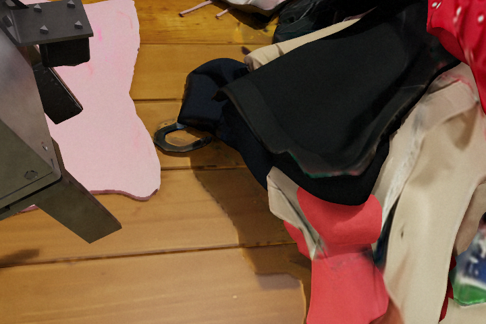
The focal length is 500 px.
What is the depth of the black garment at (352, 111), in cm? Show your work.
True size ≈ 16.7 cm
Opposite edges: (270, 157), (454, 56)
Apparent size = √((454 − 270)² + (157 − 56)²) = 210 px
Depth = focal length × true size ÷ apparent size = 500 × 16.7 ÷ 210 = 39.8 cm
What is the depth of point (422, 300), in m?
0.405
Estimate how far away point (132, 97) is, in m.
0.567
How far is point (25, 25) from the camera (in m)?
0.233
